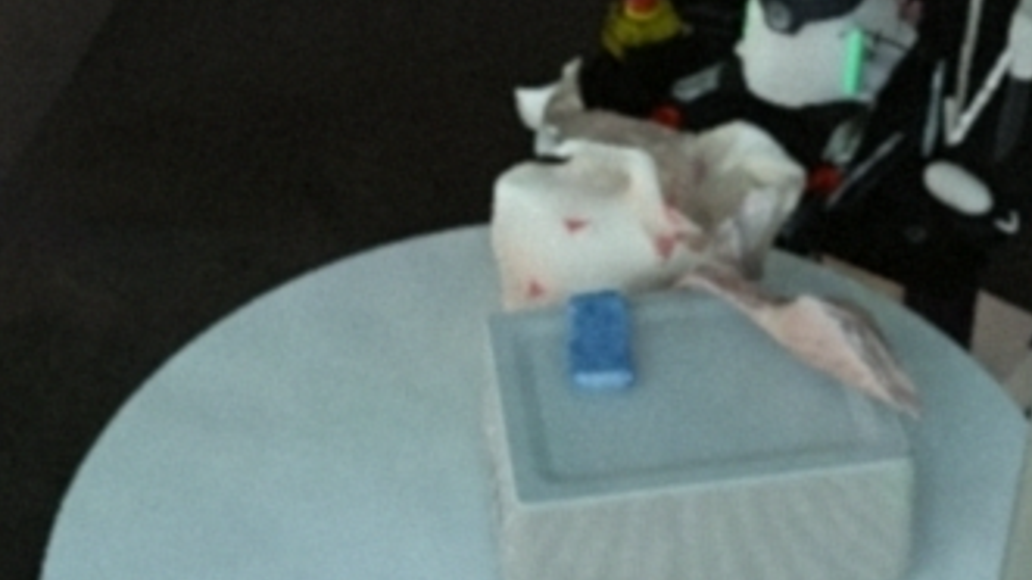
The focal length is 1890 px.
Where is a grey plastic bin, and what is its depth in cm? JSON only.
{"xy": [793, 484], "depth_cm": 166.3}
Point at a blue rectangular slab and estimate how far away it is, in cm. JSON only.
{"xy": [593, 332], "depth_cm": 179.4}
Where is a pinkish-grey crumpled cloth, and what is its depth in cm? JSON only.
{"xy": [855, 344], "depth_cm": 164.8}
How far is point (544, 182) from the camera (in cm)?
195.1
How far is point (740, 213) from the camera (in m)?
1.887
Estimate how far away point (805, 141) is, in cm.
221.0
